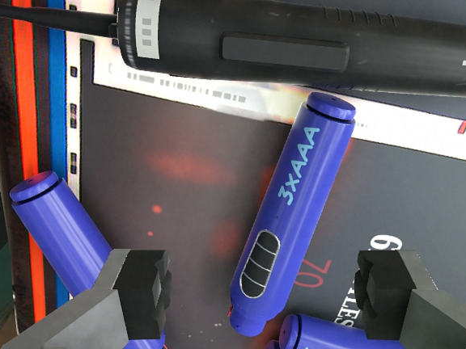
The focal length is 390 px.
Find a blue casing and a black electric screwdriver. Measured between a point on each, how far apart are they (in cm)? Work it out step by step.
Blue casing: at (315, 119), depth: about 20.5 cm
Black electric screwdriver: at (240, 49), depth: about 17.6 cm
Offset in the image plane: about 4.6 cm
Depth offset = 20.5 - 17.6 = 2.9 cm
Straight-line distance = sqrt(offset in the image plane^2 + depth offset^2) = sqrt(4.6^2 + 2.9^2) = 5.4 cm
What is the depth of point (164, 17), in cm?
17.5
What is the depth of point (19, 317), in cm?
31.8
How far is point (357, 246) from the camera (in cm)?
28.4
